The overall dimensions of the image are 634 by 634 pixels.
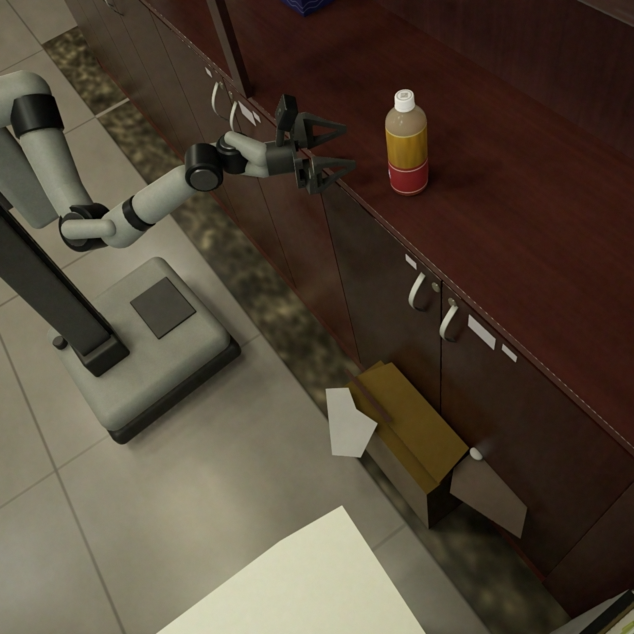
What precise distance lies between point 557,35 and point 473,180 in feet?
0.872

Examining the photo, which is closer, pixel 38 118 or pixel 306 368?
pixel 38 118

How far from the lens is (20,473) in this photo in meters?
1.952

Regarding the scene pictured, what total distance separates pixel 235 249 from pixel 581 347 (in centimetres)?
165.0

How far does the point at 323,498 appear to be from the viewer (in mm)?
1740

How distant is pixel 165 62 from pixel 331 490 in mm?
1352

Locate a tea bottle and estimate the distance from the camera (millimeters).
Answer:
[405, 168], 985 millimeters

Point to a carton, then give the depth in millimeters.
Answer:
(409, 449), 1407 millimeters

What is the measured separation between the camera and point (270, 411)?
1916 millimetres

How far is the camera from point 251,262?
2259 millimetres

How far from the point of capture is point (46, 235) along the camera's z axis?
253.2 cm

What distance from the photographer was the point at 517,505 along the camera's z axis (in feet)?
4.182

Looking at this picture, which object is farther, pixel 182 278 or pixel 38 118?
pixel 182 278

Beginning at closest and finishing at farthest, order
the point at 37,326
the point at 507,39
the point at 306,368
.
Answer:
the point at 507,39
the point at 306,368
the point at 37,326

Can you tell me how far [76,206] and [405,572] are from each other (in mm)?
1225

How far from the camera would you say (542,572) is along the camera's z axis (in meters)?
1.457

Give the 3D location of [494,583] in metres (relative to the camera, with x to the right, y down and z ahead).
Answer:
(0.460, 0.692, 1.547)

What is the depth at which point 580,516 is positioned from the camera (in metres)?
1.037

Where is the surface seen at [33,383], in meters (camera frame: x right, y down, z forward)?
(-1.015, 0.237, 2.135)
